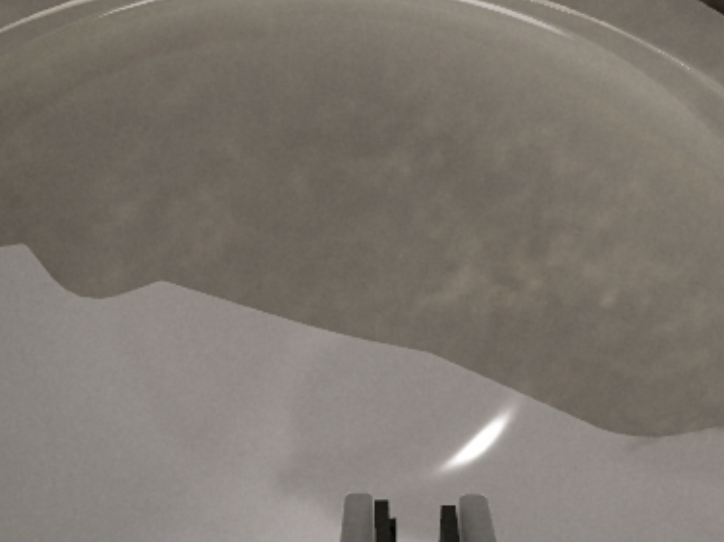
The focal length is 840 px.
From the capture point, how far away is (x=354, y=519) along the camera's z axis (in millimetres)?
116

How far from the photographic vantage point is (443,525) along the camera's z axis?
0.117 m

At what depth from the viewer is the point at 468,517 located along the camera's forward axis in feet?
0.383

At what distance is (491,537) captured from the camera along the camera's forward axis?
11.4 centimetres

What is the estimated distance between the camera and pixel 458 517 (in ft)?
0.393

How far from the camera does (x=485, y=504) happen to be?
0.389 feet
